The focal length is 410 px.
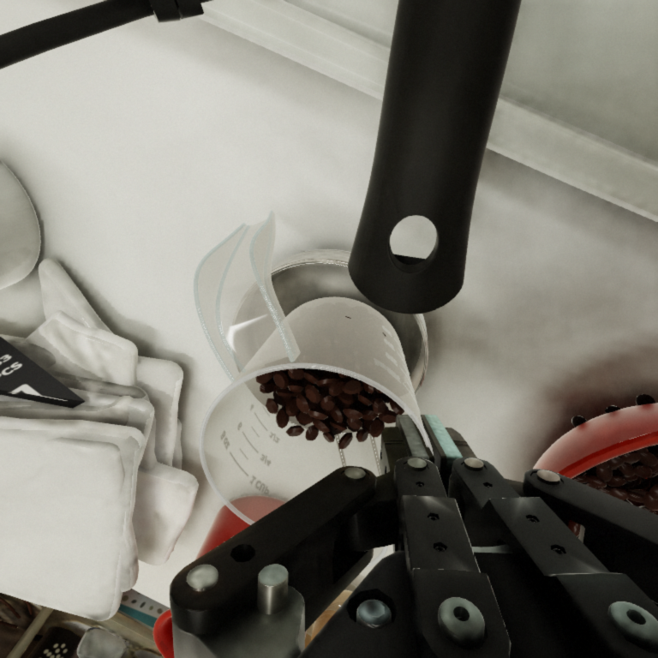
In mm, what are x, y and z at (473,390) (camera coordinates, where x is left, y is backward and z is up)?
(-78, -221, -33)

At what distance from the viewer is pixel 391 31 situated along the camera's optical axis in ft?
0.50

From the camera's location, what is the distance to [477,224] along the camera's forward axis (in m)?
0.18

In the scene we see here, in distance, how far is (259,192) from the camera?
19.2cm

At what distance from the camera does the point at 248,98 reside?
17.5cm

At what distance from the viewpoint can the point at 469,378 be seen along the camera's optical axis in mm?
218

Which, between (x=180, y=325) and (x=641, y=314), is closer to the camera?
(x=641, y=314)

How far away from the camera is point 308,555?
9.2 centimetres

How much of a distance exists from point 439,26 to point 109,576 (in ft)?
1.01

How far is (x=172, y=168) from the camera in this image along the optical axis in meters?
0.19

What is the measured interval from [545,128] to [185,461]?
0.904ft

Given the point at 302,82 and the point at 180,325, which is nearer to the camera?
the point at 302,82

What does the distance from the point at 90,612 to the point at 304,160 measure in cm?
30.0

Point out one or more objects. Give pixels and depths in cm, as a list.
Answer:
- black frying pan (431,82): 8.5 cm
- white folded napkins (116,363): 22.2 cm

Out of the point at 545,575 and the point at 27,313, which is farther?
the point at 27,313

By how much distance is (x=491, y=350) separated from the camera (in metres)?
0.21

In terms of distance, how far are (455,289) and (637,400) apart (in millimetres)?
151

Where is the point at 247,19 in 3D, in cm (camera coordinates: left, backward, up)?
(2.7, -13.4, 10.1)
